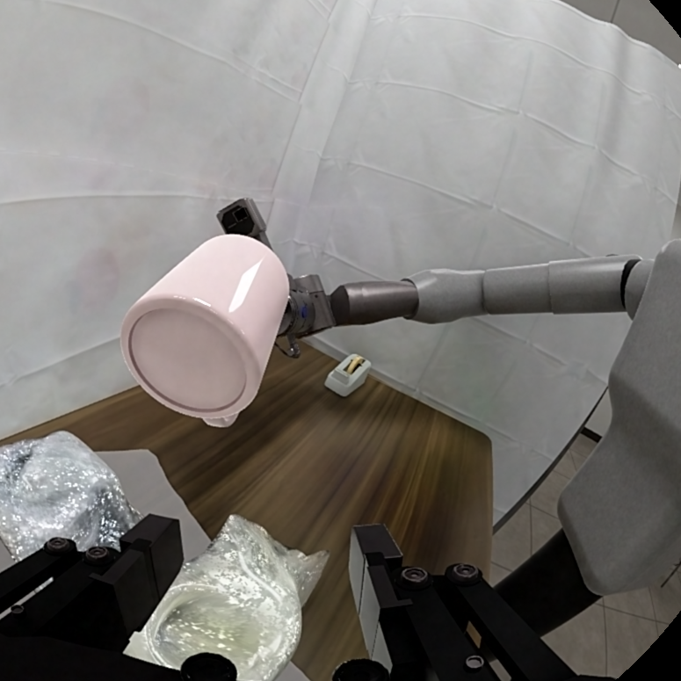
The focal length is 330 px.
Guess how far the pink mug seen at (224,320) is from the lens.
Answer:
13.5cm
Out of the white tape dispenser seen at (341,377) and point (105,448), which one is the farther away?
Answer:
The white tape dispenser seen at (341,377)
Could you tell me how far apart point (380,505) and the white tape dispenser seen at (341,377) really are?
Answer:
28.5cm
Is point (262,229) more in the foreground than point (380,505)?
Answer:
Yes
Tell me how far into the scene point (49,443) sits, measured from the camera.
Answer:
18.4cm
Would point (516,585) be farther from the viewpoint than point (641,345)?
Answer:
Yes
